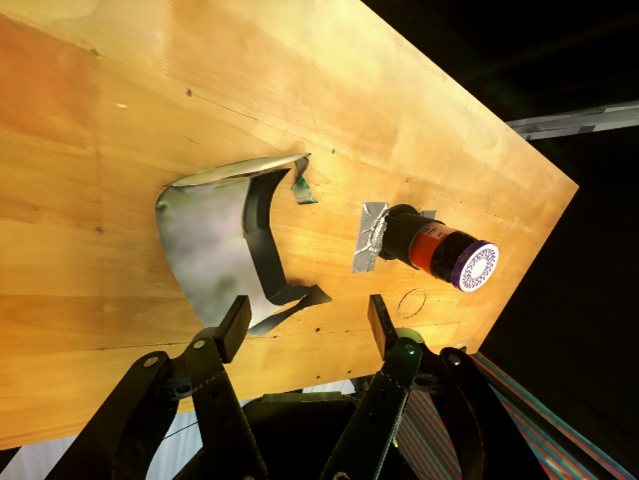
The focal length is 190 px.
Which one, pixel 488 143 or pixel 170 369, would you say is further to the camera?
pixel 488 143

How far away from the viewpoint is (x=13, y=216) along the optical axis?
6.66 inches

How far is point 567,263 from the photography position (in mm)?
581

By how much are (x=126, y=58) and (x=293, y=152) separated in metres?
0.156

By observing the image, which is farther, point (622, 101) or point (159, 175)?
point (622, 101)

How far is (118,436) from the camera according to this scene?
0.063m

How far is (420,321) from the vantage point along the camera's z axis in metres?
0.477

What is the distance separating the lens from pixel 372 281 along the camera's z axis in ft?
1.196

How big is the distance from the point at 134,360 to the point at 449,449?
140.2 cm

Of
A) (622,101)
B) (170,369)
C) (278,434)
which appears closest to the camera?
(278,434)

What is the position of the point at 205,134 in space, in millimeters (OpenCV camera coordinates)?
(-118, -108, 198)

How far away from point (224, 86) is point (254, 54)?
0.142 feet

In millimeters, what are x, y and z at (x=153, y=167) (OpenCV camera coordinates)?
(-166, -72, 192)

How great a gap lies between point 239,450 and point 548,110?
104.6cm

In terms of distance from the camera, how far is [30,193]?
16.8 centimetres

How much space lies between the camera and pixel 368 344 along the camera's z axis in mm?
430

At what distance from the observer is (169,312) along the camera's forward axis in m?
0.247
